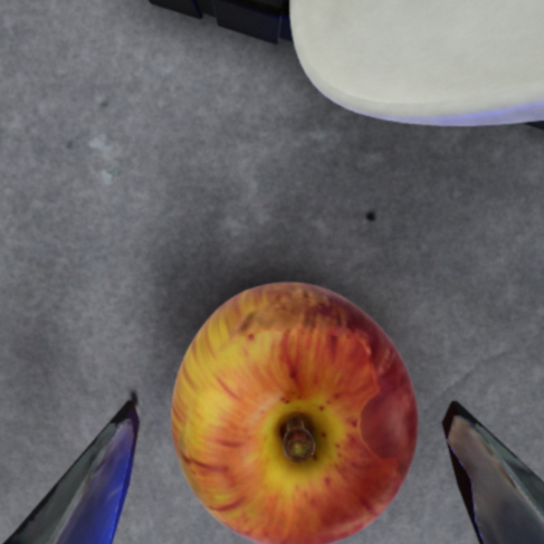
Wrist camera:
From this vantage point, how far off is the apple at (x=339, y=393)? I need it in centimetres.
about 9.7 cm
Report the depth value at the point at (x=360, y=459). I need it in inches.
about 3.9 in
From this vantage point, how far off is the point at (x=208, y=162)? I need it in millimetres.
about 149 mm
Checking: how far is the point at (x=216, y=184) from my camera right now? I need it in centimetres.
about 15.0 cm
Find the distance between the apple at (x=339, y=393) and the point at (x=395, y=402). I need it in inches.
about 0.6 in
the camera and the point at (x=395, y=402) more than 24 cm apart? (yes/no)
no
